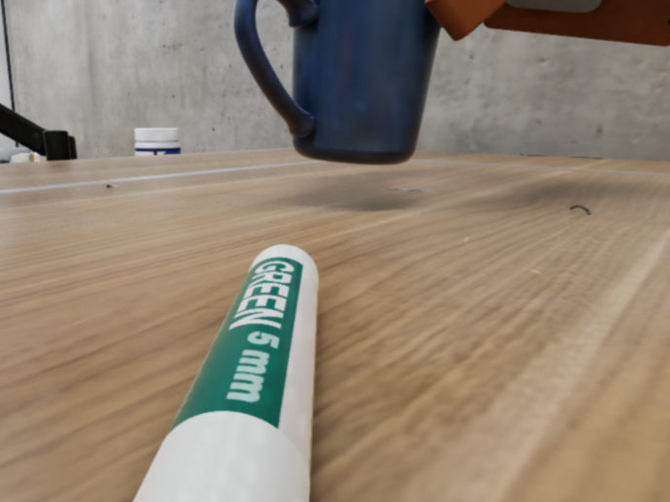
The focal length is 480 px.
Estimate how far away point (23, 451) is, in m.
0.07
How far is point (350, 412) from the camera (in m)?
0.08
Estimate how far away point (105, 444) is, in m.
0.08
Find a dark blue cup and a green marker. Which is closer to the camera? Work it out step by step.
Dark blue cup: at (346, 26), depth ≈ 24.0 cm
Green marker: at (245, 397), depth ≈ 5.6 cm
Comparison: 5.6 < 24.0
Closer: green marker
